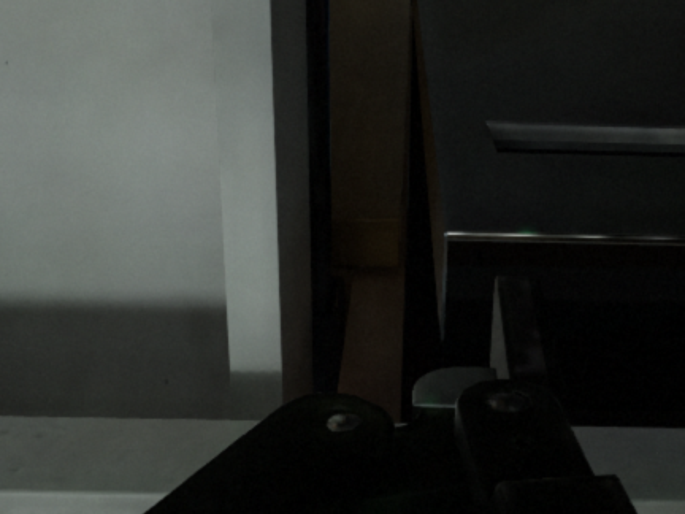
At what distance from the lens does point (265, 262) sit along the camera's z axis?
261 mm

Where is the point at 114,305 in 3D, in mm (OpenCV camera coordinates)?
(-75, 16, 371)

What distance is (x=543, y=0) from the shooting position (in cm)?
65.7

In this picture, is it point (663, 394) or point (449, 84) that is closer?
point (663, 394)

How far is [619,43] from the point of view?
0.51m

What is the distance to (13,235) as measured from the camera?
1.191ft

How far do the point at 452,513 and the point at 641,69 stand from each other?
36.5 cm

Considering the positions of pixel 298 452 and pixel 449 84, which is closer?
pixel 298 452

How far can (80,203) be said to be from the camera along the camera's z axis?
358 millimetres

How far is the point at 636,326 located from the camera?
25.6 cm

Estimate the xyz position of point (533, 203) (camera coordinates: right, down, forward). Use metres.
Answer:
(0.048, -0.013, 0.271)

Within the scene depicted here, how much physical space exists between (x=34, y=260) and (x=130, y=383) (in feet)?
0.17

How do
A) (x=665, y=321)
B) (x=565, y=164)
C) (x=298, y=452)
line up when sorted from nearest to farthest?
(x=298, y=452) → (x=665, y=321) → (x=565, y=164)

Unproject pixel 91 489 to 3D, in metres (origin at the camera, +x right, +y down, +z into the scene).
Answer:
(-0.046, 0.043, 0.208)

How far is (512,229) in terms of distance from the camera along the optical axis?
25.2cm

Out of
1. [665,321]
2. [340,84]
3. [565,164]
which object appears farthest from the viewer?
[340,84]

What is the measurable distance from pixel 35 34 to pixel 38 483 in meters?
0.17

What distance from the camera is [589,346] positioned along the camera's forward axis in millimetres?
259

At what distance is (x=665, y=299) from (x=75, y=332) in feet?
0.67

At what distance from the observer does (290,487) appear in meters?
0.11

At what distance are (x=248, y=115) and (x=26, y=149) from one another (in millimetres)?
129

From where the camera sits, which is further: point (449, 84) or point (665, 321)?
point (449, 84)

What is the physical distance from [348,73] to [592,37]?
135 millimetres
